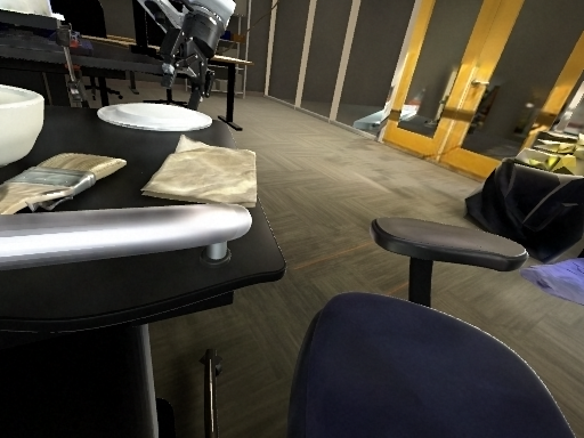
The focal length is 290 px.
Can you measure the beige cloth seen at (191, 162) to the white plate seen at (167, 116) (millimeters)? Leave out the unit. 217
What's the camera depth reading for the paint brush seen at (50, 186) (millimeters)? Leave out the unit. 241
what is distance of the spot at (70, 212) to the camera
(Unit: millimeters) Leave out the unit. 74
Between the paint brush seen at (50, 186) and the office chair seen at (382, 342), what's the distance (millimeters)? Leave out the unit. 431
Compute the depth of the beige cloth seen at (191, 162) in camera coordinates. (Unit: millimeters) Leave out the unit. 347
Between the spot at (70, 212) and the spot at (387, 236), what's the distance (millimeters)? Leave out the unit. 429
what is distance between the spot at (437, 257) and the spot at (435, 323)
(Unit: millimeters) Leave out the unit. 114
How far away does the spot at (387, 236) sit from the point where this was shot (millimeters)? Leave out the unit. 450
